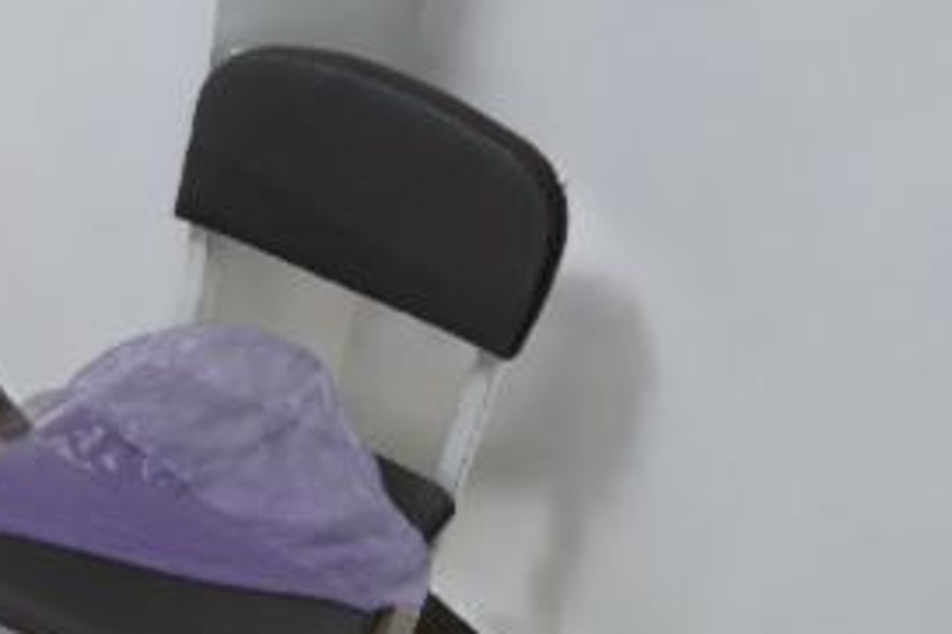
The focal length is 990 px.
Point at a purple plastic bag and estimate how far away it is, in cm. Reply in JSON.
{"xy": [232, 401], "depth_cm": 88.3}
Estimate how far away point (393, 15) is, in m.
1.132
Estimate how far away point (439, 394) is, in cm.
130.1
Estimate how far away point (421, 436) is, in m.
1.343
